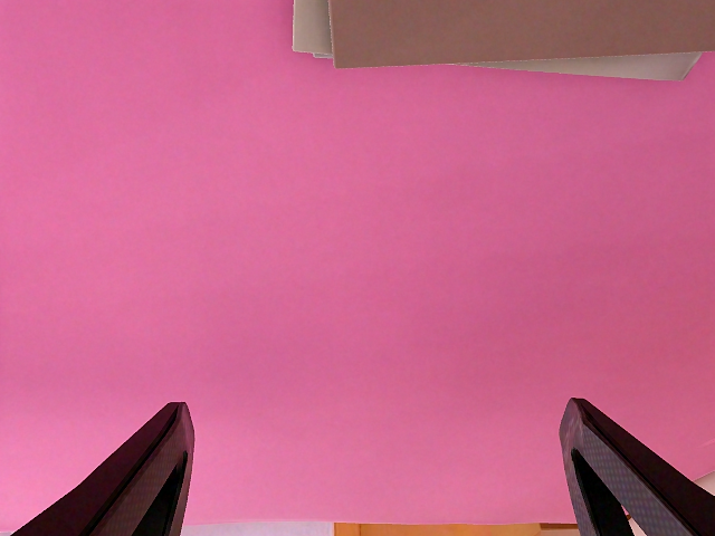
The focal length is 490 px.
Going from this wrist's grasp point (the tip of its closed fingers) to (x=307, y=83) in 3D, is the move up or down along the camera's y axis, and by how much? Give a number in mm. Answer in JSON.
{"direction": "up", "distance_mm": 171}

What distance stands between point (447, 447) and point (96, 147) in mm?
705

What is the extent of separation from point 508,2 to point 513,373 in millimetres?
506

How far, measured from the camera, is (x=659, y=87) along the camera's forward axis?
0.360 metres

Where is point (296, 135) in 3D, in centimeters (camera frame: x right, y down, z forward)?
(-4.7, -10.1, 37.9)

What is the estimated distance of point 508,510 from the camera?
1.135 m

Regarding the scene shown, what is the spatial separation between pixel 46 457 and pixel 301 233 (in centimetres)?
67.7

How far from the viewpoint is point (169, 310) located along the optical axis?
0.535 metres

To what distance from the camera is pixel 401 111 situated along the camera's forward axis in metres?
0.366

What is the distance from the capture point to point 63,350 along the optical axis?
0.584m

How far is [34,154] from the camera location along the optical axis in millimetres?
383

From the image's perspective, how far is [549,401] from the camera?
2.390 feet

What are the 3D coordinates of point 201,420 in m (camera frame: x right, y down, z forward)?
(-0.231, 0.226, 0.734)

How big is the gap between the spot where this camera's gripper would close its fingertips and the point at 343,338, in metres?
0.462

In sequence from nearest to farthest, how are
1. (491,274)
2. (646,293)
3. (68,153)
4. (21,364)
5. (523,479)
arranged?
(68,153) → (491,274) → (646,293) → (21,364) → (523,479)

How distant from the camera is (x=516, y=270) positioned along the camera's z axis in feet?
1.660

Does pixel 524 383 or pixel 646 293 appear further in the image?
pixel 524 383

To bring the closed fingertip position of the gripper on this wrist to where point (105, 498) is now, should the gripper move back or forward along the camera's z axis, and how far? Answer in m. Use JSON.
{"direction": "back", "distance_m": 0.039}

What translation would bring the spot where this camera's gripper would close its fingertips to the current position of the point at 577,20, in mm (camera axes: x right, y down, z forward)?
(115, -177, 144)

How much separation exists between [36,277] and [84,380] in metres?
0.204

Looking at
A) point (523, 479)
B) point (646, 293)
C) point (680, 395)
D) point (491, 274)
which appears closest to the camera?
point (491, 274)

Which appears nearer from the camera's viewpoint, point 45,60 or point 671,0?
point 671,0

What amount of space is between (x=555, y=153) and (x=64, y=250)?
0.445 m

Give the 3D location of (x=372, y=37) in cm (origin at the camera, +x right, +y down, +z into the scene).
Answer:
(0.8, -12.8, 27.5)

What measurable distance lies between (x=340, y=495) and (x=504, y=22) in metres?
0.957

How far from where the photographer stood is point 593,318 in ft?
1.885

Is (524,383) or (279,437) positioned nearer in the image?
(524,383)
